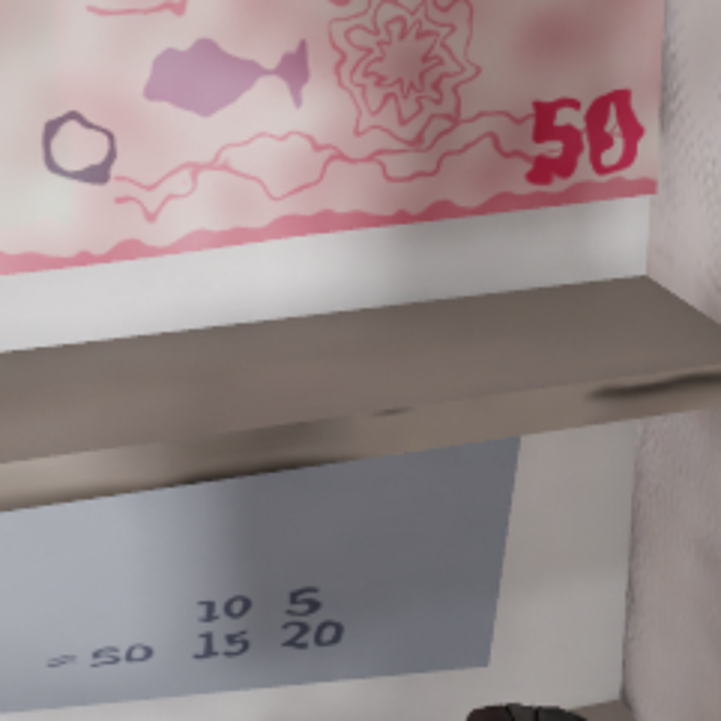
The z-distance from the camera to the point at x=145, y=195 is twenty-eight centimetres.
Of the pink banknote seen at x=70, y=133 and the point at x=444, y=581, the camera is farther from the point at x=444, y=581.
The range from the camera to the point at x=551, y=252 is thirty-one centimetres.
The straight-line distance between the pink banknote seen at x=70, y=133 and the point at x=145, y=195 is two centimetres.
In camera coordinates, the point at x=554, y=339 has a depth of twenty-nine centimetres.
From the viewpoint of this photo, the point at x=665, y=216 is thirty-one centimetres away.
